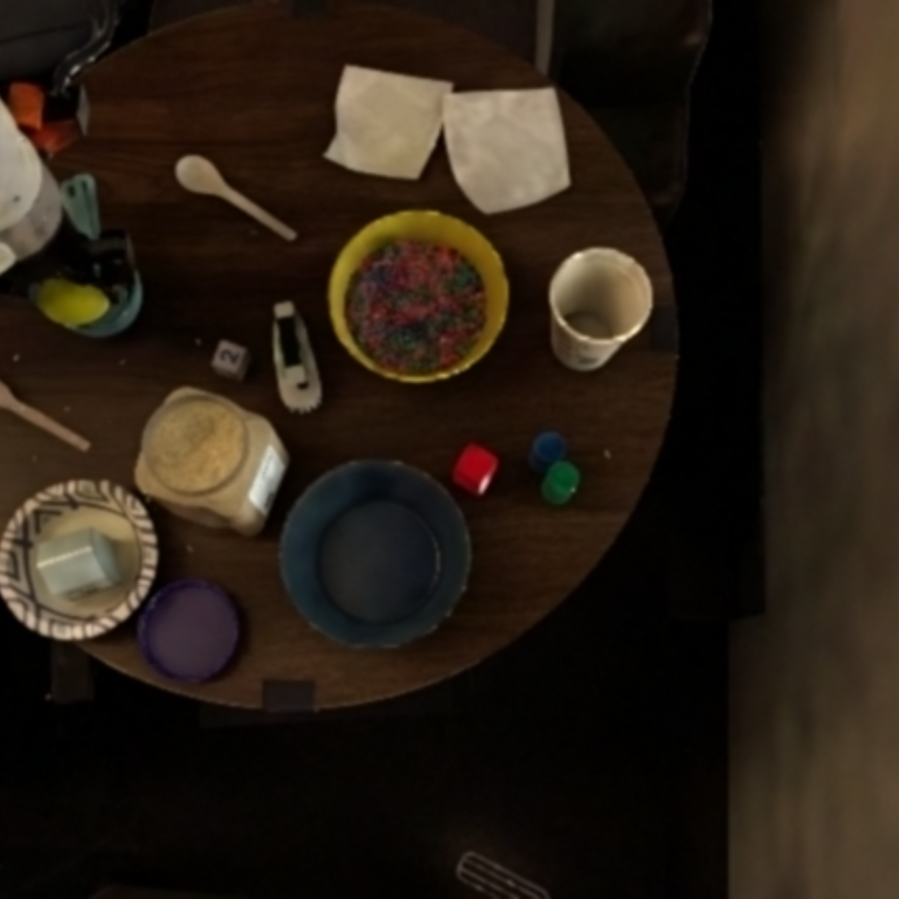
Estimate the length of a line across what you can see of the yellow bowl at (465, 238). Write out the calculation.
True size ≈ 17.4 cm
Edge pixels: (329, 296), (507, 296)
Apparent size = 507 - 329 = 178 px
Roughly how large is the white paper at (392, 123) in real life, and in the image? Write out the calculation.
True size ≈ 11.3 cm
Edge pixels: (337, 110), (438, 135)
Apparent size = sqrt((438 - 337)^2 + (135 - 110)^2) = 104 px
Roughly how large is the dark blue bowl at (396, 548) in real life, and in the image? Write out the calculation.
True size ≈ 17.5 cm
Edge pixels: (279, 554), (470, 554)
Apparent size = 470 - 279 = 191 px
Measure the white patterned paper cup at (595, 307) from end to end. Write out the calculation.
True size ≈ 9.1 cm
Edge pixels: (557, 270), (626, 338)
Apparent size = sqrt((626 - 557)^2 + (338 - 270)^2) = 97 px
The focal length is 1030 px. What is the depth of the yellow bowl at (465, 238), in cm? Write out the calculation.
Distance = focal length * true size / apparent size = 1030 * 17.4 / 178 = 100.7 cm
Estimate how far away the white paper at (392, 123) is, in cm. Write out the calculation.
Distance = focal length * true size / apparent size = 1030 * 11.3 / 104 = 111.9 cm
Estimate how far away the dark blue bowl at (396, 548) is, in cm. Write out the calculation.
Distance = focal length * true size / apparent size = 1030 * 17.5 / 191 = 94.4 cm
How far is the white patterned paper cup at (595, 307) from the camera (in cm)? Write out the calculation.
Distance = focal length * true size / apparent size = 1030 * 9.1 / 97 = 96.6 cm
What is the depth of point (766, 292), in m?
2.022
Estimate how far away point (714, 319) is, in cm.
218.9
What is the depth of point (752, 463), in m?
2.023
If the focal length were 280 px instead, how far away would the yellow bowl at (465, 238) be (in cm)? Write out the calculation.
Distance = focal length * true size / apparent size = 280 * 17.4 / 178 = 27.4 cm
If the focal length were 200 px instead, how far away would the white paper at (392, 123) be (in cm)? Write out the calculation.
Distance = focal length * true size / apparent size = 200 * 11.3 / 104 = 21.7 cm
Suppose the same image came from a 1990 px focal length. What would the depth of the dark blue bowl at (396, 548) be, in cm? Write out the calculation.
Distance = focal length * true size / apparent size = 1990 * 17.5 / 191 = 182.3 cm
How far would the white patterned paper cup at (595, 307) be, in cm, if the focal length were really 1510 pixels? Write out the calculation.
Distance = focal length * true size / apparent size = 1510 * 9.1 / 97 = 141.7 cm
